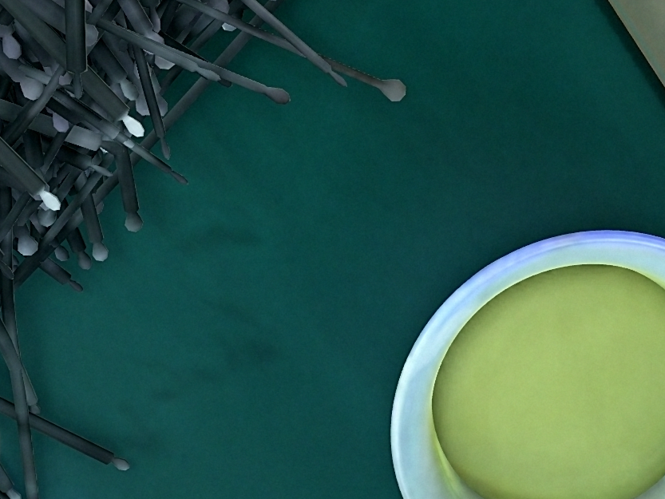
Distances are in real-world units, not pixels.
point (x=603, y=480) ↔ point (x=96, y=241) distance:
0.084 meters.
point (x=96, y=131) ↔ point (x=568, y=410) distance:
0.079 meters.
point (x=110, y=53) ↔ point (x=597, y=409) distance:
0.086 meters.
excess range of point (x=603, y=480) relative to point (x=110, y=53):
0.027 meters.
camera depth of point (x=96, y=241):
0.153 meters.
